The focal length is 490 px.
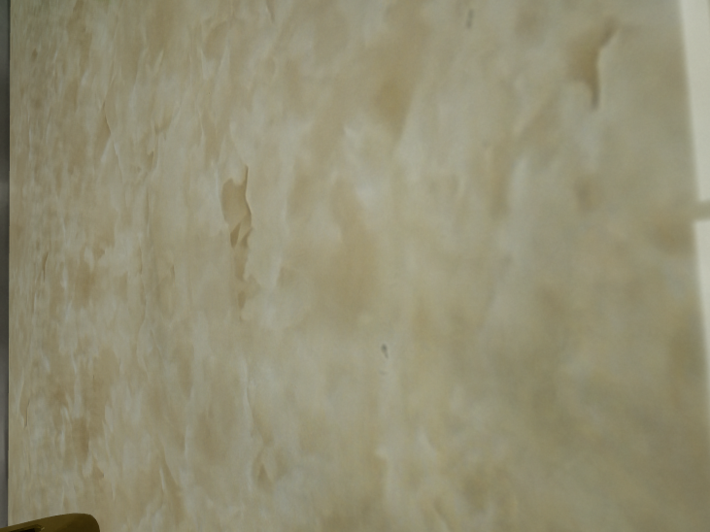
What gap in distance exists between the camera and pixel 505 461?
6.83 inches

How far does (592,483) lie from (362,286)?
115 mm

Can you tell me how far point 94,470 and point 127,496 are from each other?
5.8 cm

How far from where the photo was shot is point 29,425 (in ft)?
1.623

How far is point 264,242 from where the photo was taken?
0.264 meters

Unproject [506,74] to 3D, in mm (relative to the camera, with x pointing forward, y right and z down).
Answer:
(178, 56, -70)

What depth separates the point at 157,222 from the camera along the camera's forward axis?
1.112 ft

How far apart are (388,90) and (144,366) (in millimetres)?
258

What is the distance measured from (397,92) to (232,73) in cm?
12.6

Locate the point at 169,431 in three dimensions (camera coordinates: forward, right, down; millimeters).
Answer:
(321, -123, 110)

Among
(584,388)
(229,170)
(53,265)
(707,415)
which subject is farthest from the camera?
(53,265)

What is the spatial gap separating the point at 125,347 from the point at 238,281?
0.479 feet

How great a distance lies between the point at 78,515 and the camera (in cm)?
8.0

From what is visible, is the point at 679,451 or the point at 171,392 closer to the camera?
the point at 679,451

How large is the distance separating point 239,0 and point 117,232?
198 mm

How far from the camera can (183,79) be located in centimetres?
32.3

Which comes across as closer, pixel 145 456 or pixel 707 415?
pixel 707 415

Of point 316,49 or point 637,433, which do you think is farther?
point 316,49

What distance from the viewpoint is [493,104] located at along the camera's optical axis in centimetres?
18.1

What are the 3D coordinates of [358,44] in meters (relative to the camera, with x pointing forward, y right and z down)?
(0.225, 0.002, -0.102)

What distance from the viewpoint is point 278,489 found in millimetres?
251

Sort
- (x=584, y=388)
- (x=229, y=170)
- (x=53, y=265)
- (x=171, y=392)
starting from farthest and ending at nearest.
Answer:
(x=53, y=265), (x=171, y=392), (x=229, y=170), (x=584, y=388)

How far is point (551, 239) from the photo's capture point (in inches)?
6.53
